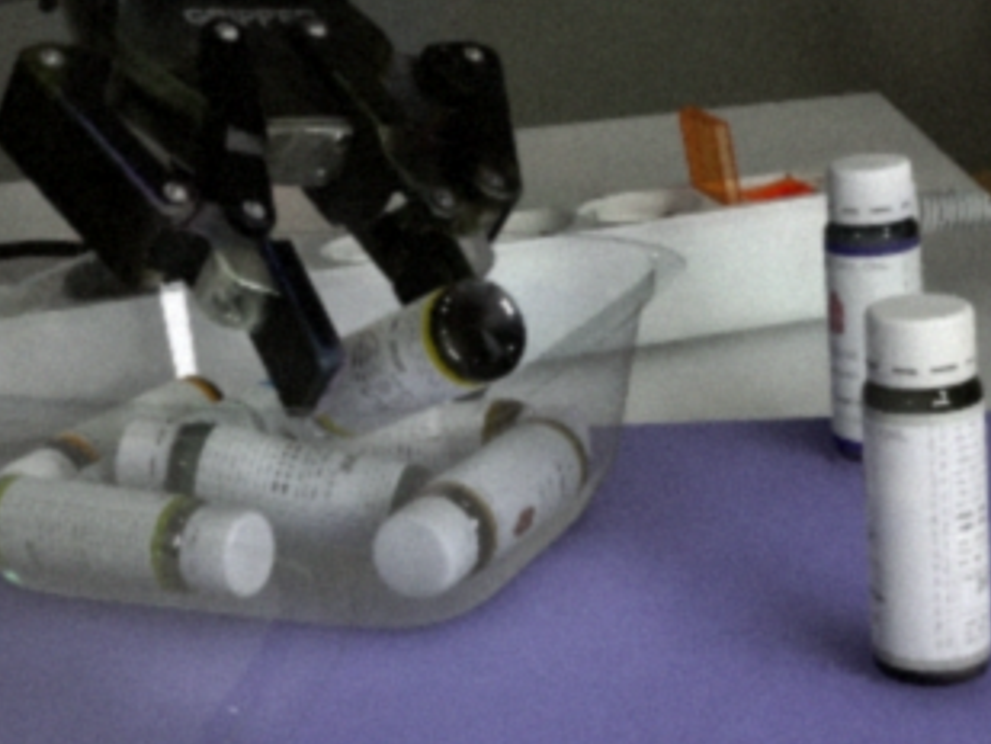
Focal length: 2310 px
how long the white bottle seen at column 938, row 553 in real life

about 63 mm

Can the hand, opened 55 mm, get around the white bottle seen at column 938, row 553?

yep

I want to know how far the white bottle seen at column 938, row 553 is from the camera.

about 459 mm

